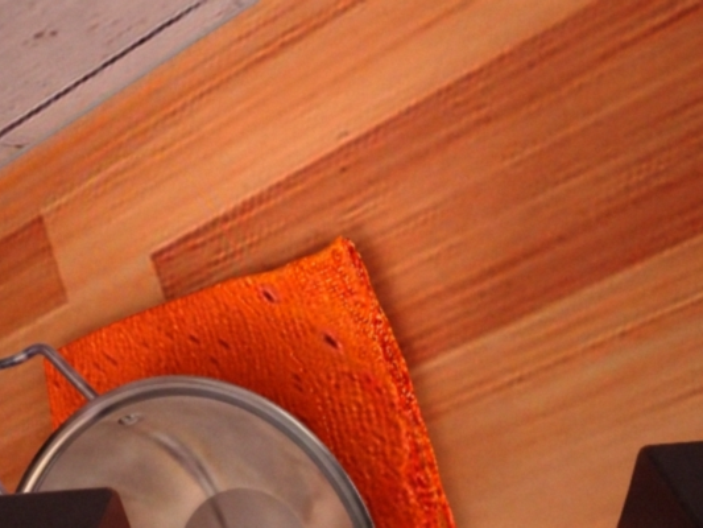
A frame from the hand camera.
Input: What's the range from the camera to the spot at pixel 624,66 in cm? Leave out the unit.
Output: 17.2
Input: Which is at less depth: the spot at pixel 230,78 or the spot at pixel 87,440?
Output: spot at pixel 87,440
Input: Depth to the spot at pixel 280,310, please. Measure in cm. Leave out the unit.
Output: 18.8
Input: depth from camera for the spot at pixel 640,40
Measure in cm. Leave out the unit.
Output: 17.1
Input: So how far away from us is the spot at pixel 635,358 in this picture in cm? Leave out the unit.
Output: 16.5
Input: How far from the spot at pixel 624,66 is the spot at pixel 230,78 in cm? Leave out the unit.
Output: 10.3
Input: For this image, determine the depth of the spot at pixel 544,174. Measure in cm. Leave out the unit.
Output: 17.6
